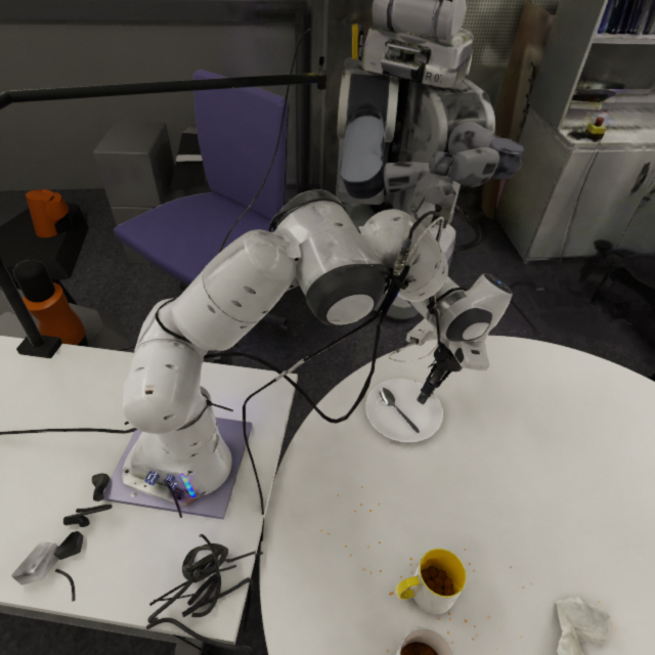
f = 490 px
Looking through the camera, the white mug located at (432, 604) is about 0.864 m away.
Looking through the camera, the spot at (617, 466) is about 1.127 m away.
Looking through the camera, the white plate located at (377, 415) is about 1.204 m away.
